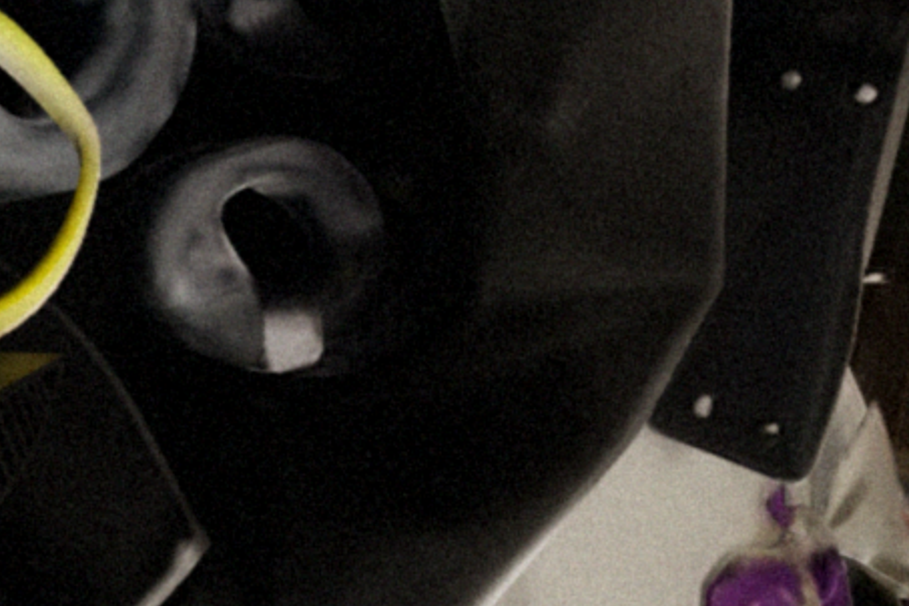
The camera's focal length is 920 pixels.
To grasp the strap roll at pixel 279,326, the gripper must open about 9 centimetres.
